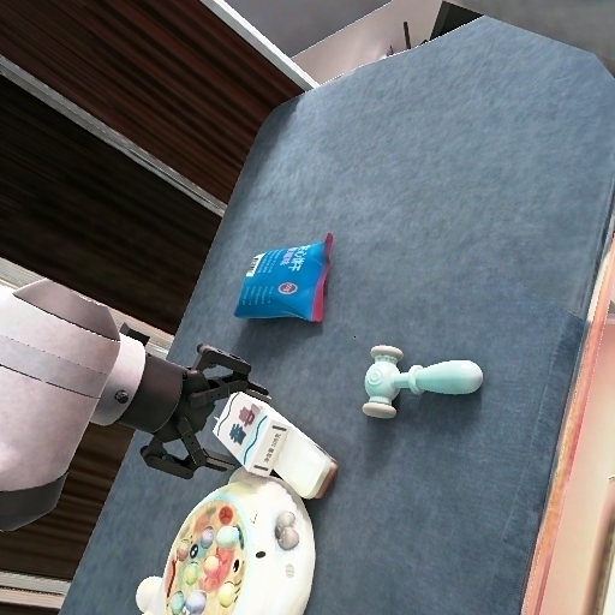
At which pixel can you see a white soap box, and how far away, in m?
(251, 435), 0.648 m

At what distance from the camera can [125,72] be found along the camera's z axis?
112.6cm

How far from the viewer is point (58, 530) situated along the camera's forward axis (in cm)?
105.4

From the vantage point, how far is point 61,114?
125.0 centimetres

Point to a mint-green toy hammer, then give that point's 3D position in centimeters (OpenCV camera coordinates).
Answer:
(453,371), at (13.1, 5.8, 52.0)

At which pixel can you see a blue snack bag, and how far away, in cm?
[282,292], 75.2 cm

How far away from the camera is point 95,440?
3.449 feet

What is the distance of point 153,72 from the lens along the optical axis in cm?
110.8

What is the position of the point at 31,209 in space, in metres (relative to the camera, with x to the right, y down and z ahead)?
(-0.493, -0.175, 1.034)

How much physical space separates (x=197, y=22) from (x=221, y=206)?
0.554 metres

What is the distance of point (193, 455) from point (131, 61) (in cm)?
81.1

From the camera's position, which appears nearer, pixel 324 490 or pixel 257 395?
pixel 324 490

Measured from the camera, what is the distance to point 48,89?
4.037 feet

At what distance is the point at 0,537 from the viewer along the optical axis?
1004 millimetres

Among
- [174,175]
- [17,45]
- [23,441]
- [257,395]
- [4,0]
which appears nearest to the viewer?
[23,441]

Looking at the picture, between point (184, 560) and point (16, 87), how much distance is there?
3.366ft

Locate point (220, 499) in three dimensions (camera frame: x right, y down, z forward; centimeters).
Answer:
(-9.9, 21.8, 65.7)

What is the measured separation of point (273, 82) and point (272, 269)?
1.501ft

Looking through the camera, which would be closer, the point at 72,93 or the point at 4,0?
the point at 4,0

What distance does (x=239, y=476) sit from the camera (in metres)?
0.684
